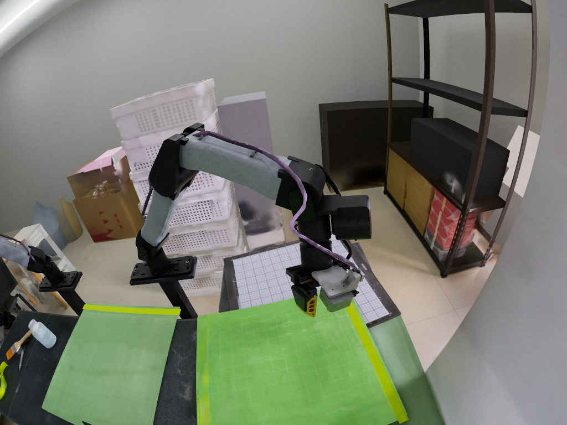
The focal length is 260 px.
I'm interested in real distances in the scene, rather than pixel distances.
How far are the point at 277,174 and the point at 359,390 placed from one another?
0.398 meters

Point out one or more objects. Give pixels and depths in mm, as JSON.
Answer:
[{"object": "yellow tape strip", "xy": [164, 312], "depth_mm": 576}, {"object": "white basket", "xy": [169, 105], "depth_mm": 1014}, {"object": "pale green cutting mat", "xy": [113, 348], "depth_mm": 483}]

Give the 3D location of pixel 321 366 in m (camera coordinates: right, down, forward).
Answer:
(0.071, 0.290, 0.433)

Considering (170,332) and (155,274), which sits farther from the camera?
(155,274)

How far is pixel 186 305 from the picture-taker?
2.571 feet

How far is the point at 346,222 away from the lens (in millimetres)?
406

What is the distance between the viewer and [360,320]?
0.506 metres

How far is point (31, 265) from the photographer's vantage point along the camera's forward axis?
1.859ft

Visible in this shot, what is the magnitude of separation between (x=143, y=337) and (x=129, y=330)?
0.052 metres

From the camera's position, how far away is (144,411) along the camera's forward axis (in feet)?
1.178

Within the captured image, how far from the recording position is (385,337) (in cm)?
46.7

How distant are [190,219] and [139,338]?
2.960 feet

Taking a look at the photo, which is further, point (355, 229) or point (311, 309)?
point (311, 309)

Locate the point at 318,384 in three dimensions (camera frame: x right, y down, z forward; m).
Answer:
(0.063, 0.311, 0.403)

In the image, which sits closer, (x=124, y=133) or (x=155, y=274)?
(x=155, y=274)

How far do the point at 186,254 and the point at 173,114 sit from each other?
815 mm

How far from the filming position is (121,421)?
0.332 metres

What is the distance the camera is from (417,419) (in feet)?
1.017
